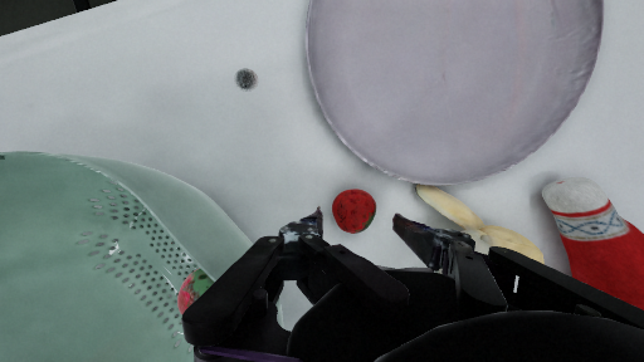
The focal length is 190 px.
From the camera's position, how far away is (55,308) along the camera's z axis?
171mm

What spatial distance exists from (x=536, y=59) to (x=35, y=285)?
507 mm

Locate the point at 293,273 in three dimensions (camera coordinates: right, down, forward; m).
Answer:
(-0.014, 0.047, 0.099)

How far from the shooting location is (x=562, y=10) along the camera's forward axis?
0.19 meters

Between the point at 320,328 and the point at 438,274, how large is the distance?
0.185 feet

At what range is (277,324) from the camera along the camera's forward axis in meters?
0.06

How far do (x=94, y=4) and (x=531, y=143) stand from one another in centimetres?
133.8

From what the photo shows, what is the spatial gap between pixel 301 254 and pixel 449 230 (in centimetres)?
11.4

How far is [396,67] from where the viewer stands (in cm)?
19.3

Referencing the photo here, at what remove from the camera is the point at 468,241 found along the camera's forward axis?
0.12 metres

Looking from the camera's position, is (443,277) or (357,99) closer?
(443,277)

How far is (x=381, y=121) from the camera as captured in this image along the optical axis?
0.20 metres

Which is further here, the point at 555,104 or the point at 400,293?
the point at 555,104

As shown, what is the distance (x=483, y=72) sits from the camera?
193mm

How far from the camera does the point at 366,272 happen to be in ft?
0.21

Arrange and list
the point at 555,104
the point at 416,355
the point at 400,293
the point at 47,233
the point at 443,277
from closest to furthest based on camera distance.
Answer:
the point at 416,355, the point at 400,293, the point at 443,277, the point at 47,233, the point at 555,104

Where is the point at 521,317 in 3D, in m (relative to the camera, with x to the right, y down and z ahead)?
(0.027, 0.019, 0.027)

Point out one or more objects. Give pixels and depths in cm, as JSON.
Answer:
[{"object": "red strawberry", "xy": [354, 215], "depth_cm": 17.9}]
